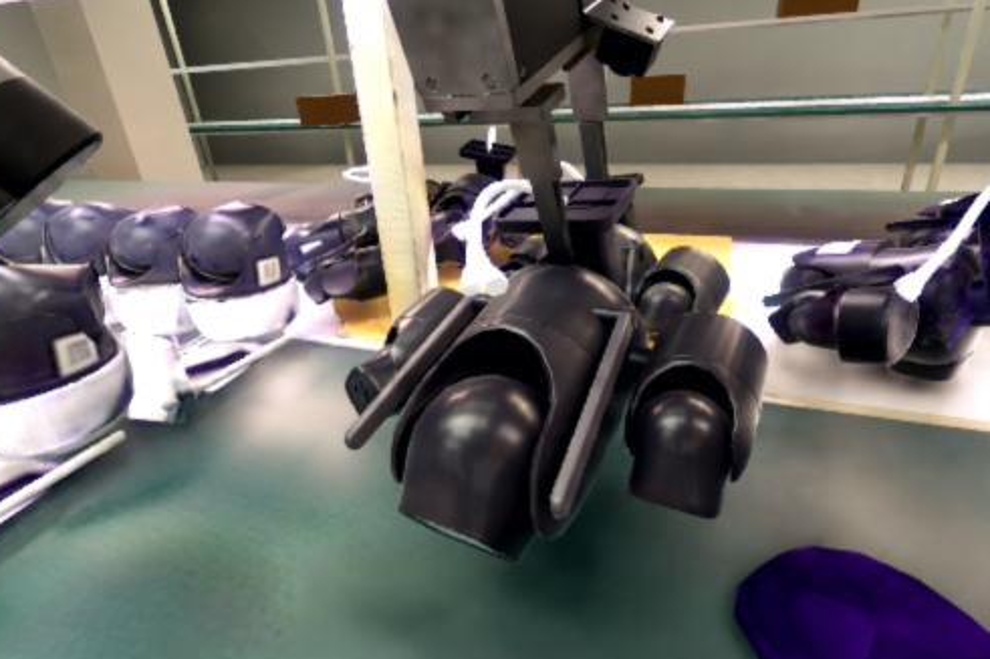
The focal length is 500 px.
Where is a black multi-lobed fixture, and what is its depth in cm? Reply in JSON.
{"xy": [575, 357], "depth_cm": 24.0}
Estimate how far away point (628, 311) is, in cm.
25.5
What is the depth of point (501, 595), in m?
0.272
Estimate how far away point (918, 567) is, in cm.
27.4
